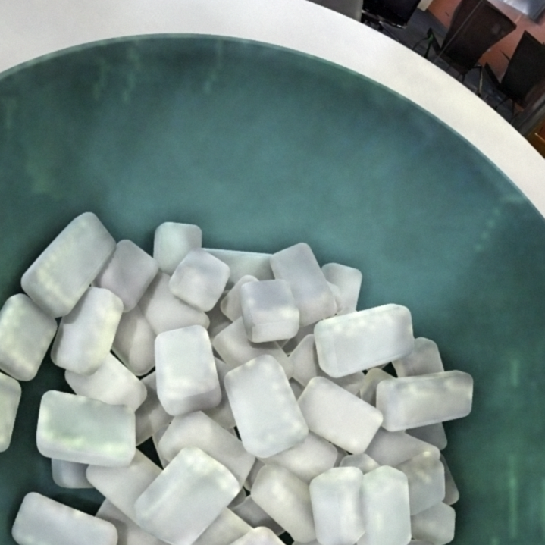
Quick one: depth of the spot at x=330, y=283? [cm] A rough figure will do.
It's about 11cm away.
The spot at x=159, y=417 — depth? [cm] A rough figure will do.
Roughly 8cm.
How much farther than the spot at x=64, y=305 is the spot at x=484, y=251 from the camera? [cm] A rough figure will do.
Looks like 3cm.
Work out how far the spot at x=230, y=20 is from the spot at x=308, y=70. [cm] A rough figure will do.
approx 22cm
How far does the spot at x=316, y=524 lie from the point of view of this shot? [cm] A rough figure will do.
The camera is 6cm from the spot at x=316, y=524.
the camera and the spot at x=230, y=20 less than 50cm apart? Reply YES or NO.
YES.
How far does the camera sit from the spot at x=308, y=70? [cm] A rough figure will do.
Around 9cm.
